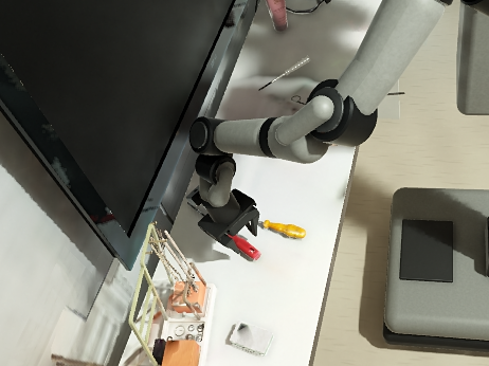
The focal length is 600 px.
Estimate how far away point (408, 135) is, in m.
2.259
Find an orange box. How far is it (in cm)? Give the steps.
Pixel: (176, 355)
Edge pixels: (163, 356), (198, 357)
Size in pixels = sqrt((198 - 163)^2 + (357 - 356)^2) = 35 px
True size: about 6.3 cm
Depth = focal length * true size / size in pixels = 600 * 6.3 / 35 = 108.0 cm
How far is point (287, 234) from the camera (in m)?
1.209
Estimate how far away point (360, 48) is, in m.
0.795
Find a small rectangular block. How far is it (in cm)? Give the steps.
Pixel: (245, 332)
Edge pixels: (233, 331), (270, 345)
Size in pixels = sqrt((270 - 233)^2 + (345 - 331)^2) = 40 px
True size: about 7.5 cm
Depth = focal length * true size / size in pixels = 600 * 7.5 / 40 = 112.5 cm
